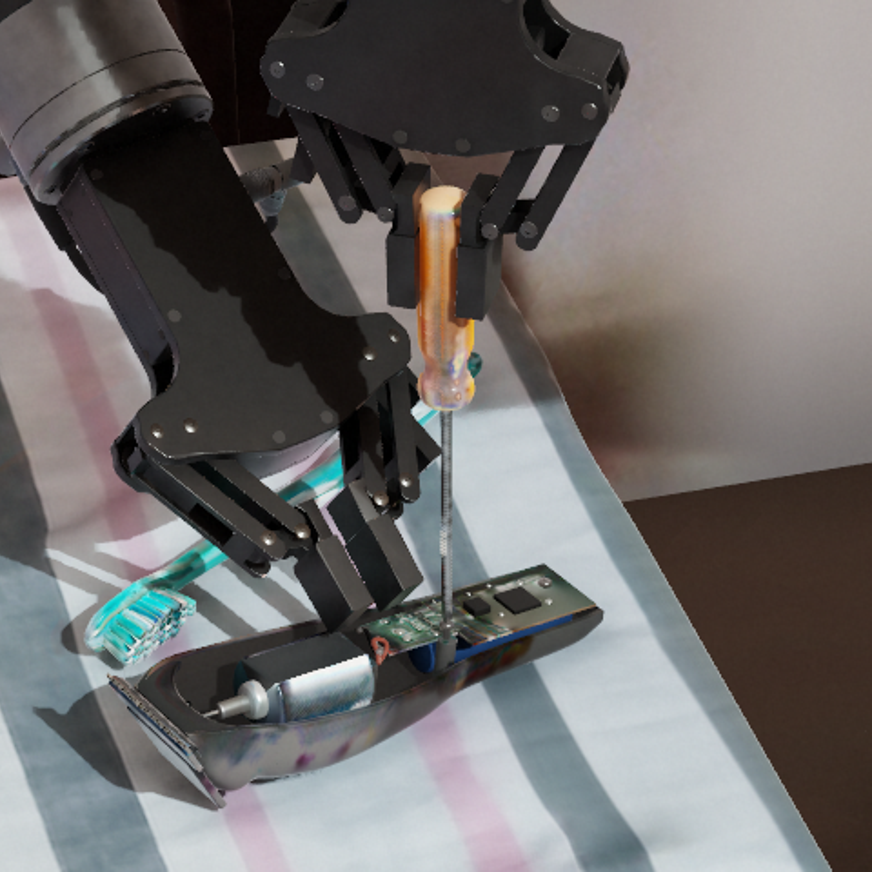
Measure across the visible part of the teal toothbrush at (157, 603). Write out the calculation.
Real span ~ 1.9 cm
Opposite edges: (140, 579), (179, 632)
Span in the image = sqrt((179 - 140)**2 + (632 - 579)**2) = 66 px
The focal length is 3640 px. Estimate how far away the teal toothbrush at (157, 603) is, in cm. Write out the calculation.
Distance from the camera = focal length * real span / span in the image = 3640 * 1.9 / 66 = 104.8 cm
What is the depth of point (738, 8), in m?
2.108
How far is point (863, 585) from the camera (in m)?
2.207
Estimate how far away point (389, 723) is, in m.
0.983
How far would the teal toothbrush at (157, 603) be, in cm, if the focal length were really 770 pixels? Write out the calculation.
Distance from the camera = focal length * real span / span in the image = 770 * 1.9 / 66 = 22.2 cm
